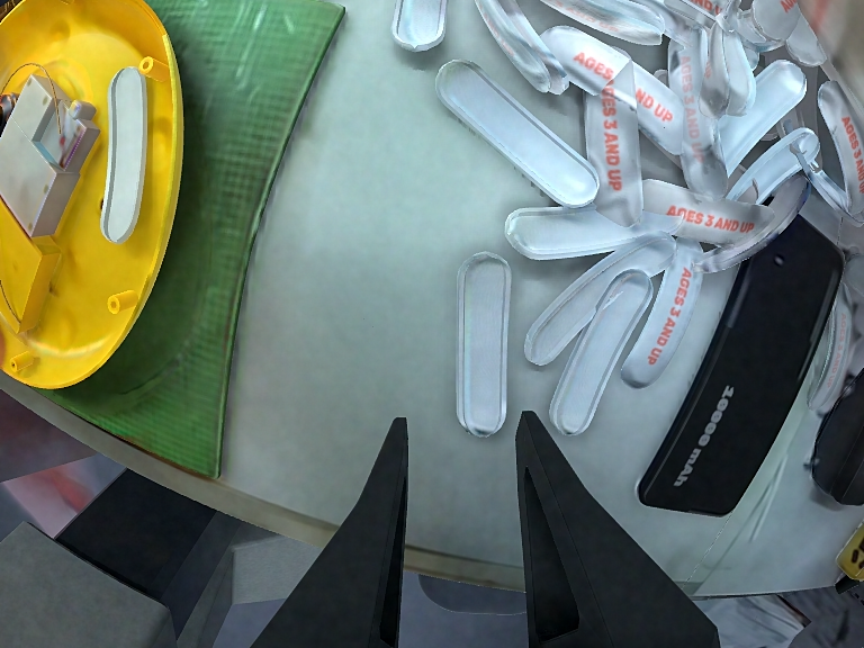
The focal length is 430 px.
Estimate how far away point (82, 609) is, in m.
0.188
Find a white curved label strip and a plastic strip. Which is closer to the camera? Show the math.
White curved label strip: at (127, 163), depth: about 13.4 cm
Plastic strip: at (484, 303), depth: about 16.3 cm
Depths: 13.4 < 16.3
Closer to the camera: white curved label strip
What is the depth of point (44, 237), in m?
0.140
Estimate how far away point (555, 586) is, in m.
0.094
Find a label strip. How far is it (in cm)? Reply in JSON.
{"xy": [555, 66], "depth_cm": 12.5}
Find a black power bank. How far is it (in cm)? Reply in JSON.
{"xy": [732, 376], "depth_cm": 16.5}
